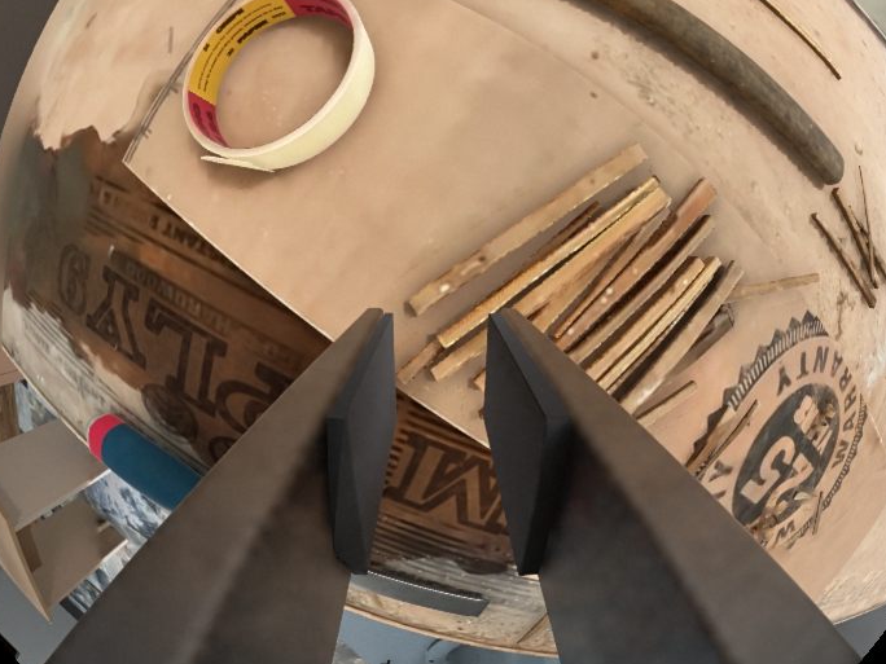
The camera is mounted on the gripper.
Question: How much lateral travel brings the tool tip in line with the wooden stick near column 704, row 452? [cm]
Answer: Roughly 13.0 centimetres right.

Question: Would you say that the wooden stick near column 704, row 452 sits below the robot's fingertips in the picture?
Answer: Yes.

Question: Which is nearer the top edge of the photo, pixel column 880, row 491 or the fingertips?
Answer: The fingertips are closer to the top edge than pixel column 880, row 491.

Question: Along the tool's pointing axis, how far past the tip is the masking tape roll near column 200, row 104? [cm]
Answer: Roughly 6.5 centimetres.

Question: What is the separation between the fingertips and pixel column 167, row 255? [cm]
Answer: 18.0 centimetres in a straight line.

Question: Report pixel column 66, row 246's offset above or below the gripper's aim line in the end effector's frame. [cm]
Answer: Move 3.6 centimetres up.

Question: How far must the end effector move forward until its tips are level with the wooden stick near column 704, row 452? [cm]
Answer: 4.1 centimetres along the approach axis.

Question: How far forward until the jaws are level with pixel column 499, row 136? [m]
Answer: 0.068 metres.

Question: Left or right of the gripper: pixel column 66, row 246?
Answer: Left, I think.

